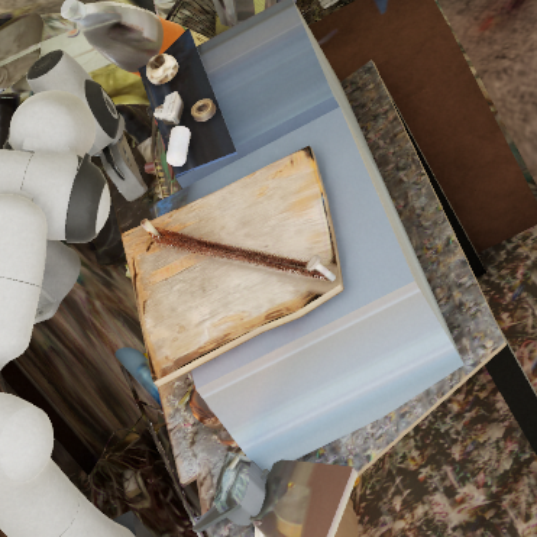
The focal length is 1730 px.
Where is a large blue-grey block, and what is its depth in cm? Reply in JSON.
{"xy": [342, 339], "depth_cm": 218.8}
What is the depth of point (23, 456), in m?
2.084
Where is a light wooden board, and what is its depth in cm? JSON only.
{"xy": [216, 265], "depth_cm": 232.0}
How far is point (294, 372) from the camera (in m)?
2.212
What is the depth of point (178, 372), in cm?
222.7
